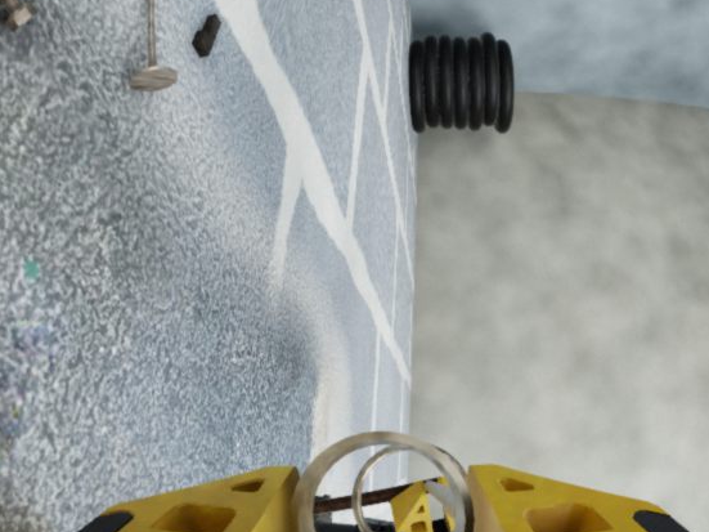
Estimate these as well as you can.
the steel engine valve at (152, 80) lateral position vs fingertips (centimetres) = left by 15.6
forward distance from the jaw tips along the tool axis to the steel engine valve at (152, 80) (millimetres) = 237
